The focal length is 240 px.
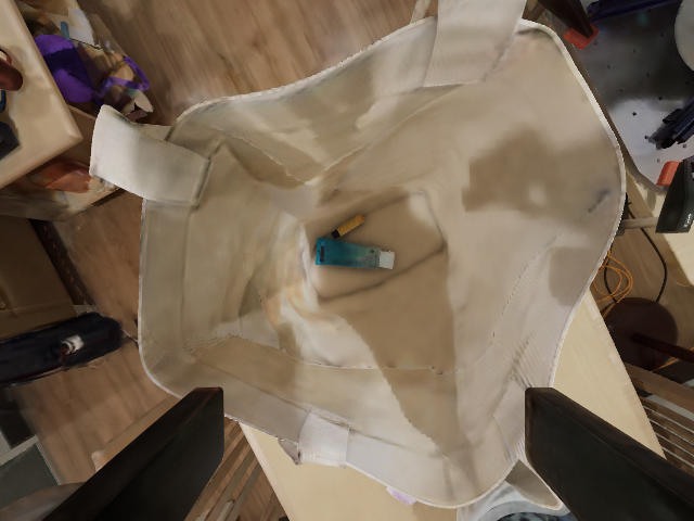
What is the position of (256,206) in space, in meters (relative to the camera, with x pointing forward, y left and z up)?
(0.231, 0.088, 0.052)

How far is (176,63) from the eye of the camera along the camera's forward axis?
1.226 metres

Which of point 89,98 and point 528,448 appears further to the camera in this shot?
point 89,98

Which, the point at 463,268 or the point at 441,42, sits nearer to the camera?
the point at 441,42

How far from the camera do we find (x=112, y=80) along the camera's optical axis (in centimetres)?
102.4

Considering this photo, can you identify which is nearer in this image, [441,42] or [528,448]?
[528,448]

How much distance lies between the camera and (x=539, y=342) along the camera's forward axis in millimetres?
133

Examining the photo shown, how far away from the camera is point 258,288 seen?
0.929 ft

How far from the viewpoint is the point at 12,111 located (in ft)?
2.763

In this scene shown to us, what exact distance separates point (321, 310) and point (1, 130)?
1328 millimetres

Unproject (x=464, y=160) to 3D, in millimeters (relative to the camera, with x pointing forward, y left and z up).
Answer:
(226, -113, 96)

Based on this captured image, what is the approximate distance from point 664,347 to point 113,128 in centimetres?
179.7

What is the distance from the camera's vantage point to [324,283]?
471mm

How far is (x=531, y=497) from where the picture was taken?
0.427 feet

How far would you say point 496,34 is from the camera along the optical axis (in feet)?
0.323

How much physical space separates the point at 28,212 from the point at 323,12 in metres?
1.723

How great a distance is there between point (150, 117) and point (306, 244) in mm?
1464
